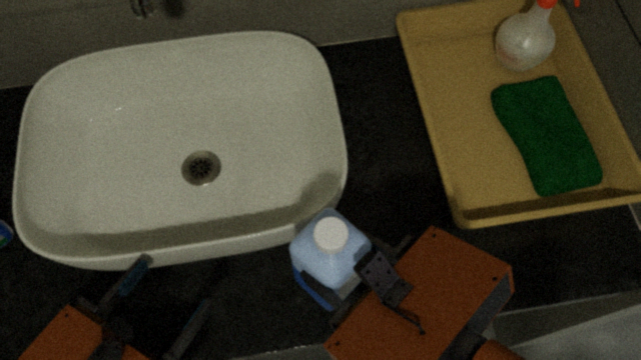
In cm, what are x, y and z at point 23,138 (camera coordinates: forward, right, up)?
(69.4, -41.6, 5.8)

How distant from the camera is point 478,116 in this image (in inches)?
33.29

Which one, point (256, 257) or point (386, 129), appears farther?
point (386, 129)

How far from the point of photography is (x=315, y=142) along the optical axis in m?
0.78

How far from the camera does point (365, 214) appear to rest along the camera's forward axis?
0.78m

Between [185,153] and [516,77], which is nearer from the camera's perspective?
[185,153]

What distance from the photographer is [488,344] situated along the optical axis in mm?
394

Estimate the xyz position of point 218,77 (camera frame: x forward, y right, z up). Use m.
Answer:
(0.824, -0.169, 0.171)

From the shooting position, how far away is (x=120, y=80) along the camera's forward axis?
800mm

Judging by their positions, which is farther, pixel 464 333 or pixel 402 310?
pixel 402 310

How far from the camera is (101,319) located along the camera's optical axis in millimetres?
546

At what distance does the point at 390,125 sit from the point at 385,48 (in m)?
0.17

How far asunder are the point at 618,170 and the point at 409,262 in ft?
1.61

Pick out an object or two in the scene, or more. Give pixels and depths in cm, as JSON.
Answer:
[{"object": "white spray bottle", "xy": [531, 36], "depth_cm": 81.7}, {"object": "white cap", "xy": [326, 237], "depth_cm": 46.7}, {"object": "white vessel sink", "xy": [262, 110], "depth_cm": 83.1}]

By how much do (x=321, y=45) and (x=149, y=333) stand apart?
567 millimetres

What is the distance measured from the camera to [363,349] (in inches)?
16.68

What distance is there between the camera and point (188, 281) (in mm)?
732

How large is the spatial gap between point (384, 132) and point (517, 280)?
1.023 ft
